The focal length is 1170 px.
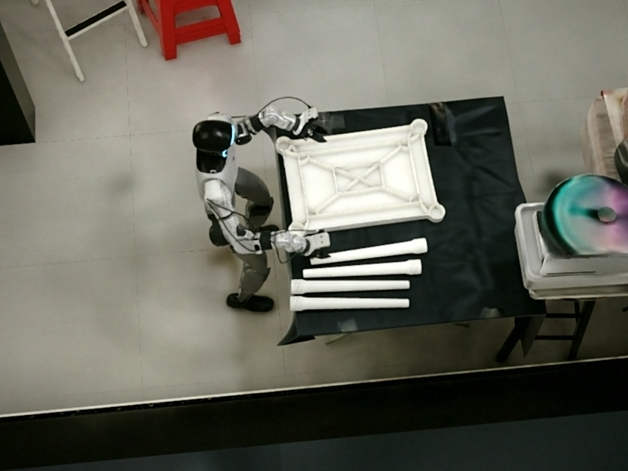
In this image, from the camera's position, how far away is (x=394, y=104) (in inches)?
215.52

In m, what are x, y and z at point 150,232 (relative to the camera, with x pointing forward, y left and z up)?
(5.198, 0.726, 0.015)

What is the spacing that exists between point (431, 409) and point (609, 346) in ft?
2.71

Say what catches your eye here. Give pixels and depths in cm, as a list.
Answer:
- red stool (163, 25): 530.7 cm
- white table leg (417, 244): 430.6 cm

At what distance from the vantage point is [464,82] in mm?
5527

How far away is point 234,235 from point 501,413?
1514 mm

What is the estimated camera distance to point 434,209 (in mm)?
4415

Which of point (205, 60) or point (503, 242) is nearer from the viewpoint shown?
point (503, 242)

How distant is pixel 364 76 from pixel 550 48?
90.6 cm

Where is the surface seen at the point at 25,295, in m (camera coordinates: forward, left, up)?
(5.070, 1.253, -0.261)

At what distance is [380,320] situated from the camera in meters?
4.25

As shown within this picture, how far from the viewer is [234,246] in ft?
13.56

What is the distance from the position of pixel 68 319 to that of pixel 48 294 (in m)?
0.15

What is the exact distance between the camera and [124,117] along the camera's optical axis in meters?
5.42

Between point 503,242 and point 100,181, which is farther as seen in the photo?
point 100,181

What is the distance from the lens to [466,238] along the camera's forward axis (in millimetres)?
4373

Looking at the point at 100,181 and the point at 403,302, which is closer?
the point at 403,302

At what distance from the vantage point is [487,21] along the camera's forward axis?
222.98 inches
